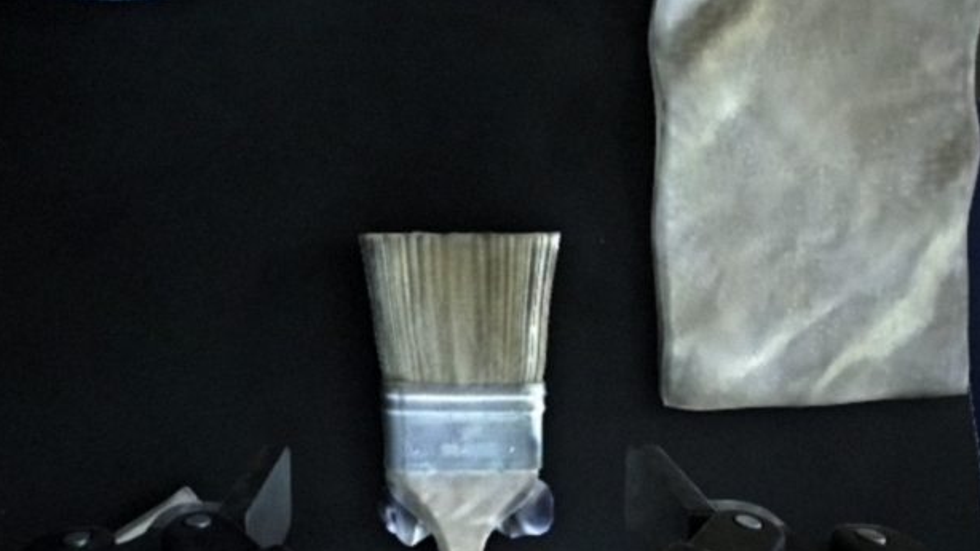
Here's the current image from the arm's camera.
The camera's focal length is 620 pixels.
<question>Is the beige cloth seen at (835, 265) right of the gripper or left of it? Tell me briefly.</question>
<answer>Should be right.</answer>
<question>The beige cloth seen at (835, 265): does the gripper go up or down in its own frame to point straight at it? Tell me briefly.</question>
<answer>Go up.</answer>
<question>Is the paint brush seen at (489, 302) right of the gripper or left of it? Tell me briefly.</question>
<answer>Should be right.</answer>
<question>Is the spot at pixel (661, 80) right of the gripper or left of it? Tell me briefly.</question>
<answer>Should be right.</answer>
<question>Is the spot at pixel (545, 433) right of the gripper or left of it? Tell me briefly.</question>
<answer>Should be right.</answer>
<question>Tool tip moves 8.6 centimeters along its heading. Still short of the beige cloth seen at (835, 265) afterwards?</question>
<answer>nope</answer>
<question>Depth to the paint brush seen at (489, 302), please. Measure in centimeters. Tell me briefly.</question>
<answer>Estimated at 20.7 centimeters.</answer>
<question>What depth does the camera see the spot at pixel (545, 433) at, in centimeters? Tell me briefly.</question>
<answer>Around 22.9 centimeters.</answer>
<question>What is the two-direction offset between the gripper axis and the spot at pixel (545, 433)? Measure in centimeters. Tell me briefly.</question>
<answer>Move 3.6 centimeters to the right and 1.3 centimeters down.</answer>
